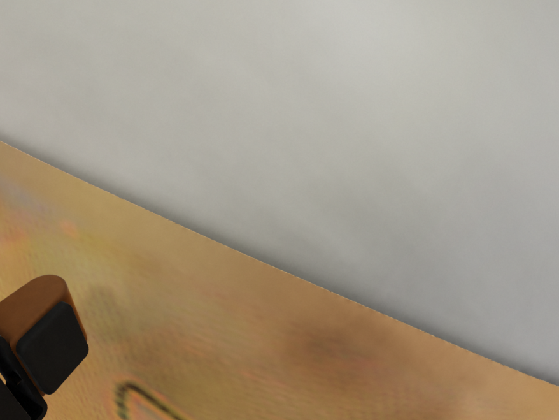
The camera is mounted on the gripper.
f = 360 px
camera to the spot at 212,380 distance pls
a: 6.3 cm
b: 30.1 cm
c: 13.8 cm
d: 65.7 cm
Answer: c
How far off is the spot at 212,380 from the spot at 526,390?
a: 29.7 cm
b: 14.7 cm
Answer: b
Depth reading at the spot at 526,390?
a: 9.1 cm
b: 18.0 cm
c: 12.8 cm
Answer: c
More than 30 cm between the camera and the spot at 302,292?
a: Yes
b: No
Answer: b
